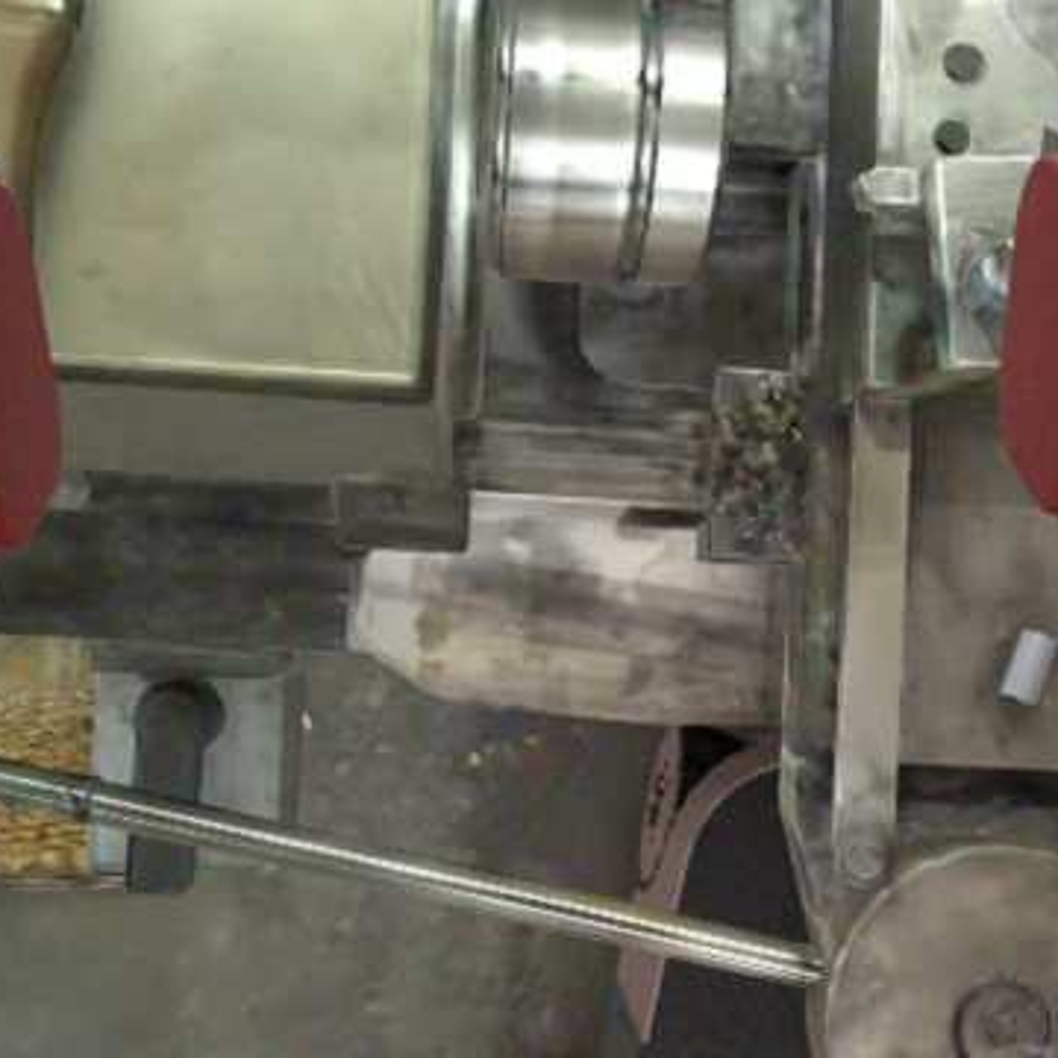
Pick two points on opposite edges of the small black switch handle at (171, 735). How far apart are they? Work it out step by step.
Physical size ≈ 3.2 cm
Edge pixels: (132, 726), (210, 744)
Apparent size = √((210 − 132)² + (744 − 726)²) = 80 px
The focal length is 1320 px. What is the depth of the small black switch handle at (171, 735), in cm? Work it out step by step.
Depth = focal length × physical size ÷ apparent size = 1320 × 3.2 ÷ 80 = 52.8 cm
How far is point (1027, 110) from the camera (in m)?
0.36
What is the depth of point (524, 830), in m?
1.22
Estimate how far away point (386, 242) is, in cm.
24.5
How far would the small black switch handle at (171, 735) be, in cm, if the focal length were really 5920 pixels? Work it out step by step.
Depth = focal length × physical size ÷ apparent size = 5920 × 3.2 ÷ 80 = 236.8 cm
